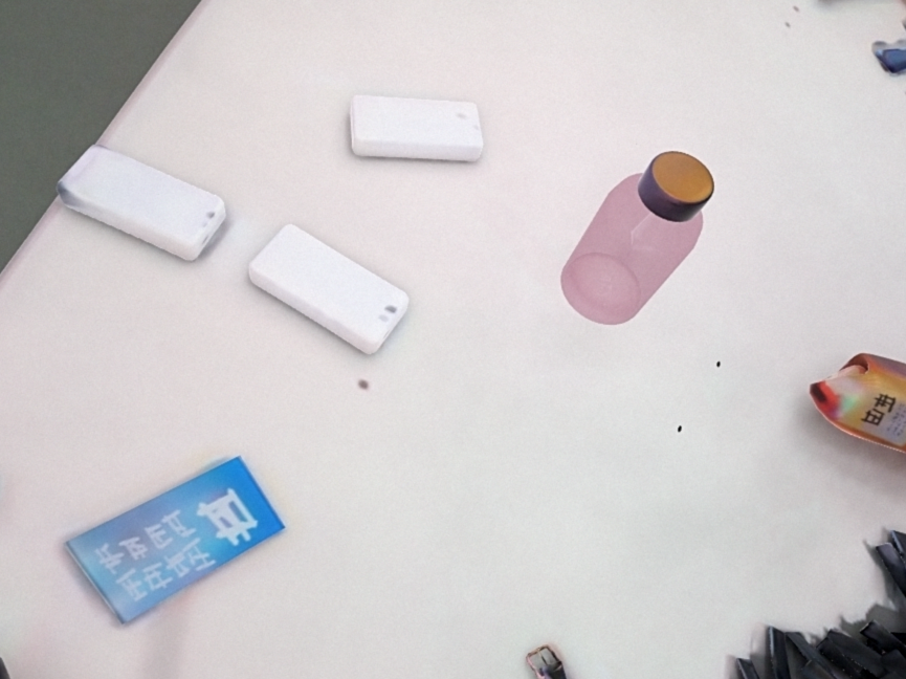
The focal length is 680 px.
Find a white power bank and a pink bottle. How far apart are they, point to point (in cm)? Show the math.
White power bank: at (182, 207), depth: about 68.3 cm
Pink bottle: at (606, 291), depth: about 68.5 cm
Difference across the image: about 43.3 cm
Depth difference = 68.5 - 68.3 = 0.2 cm
Distance = sqrt(difference across the image^2 + depth difference^2) = sqrt(43.3^2 + 0.2^2) = 43.3 cm
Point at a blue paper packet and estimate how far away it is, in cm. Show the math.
Location: (159, 556)
Opposite edges: (152, 498), (199, 578)
Apparent size = sqrt((199 - 152)^2 + (578 - 498)^2) = 93 px
Actual size: about 7.9 cm
Distance from the camera = focal length * actual size / apparent size = 680 * 7.9 / 93 = 57.8 cm
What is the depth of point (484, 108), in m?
0.85
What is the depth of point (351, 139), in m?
0.80
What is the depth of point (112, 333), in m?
0.64
